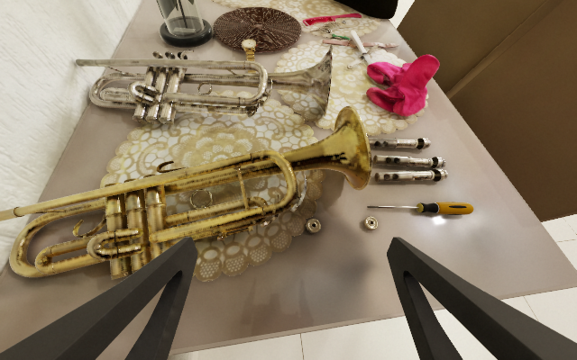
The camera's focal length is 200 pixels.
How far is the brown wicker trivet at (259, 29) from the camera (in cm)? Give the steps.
True size ~ 25.0 cm
Opposite edges: (212, 29), (302, 29)
Size in the image = 302 - 212 = 90 px
Distance = focal length * true size / size in the image = 200 * 25.0 / 90 = 55.6 cm
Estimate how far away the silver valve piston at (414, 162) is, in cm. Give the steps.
True size ~ 12.5 cm
Opposite edges: (373, 161), (446, 163)
Size in the image = sqrt((446 - 373)**2 + (163 - 161)**2) = 73 px
Distance = focal length * true size / size in the image = 200 * 12.5 / 73 = 34.2 cm
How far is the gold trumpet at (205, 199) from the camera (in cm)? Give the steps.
True size ~ 47.4 cm
Opposite edges: (9, 259), (370, 150)
Size in the image = sqrt((370 - 9)**2 + (259 - 150)**2) = 377 px
Distance = focal length * true size / size in the image = 200 * 47.4 / 377 = 25.1 cm
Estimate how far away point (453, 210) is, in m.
0.307
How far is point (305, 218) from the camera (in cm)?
30.3
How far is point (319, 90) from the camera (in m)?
0.346
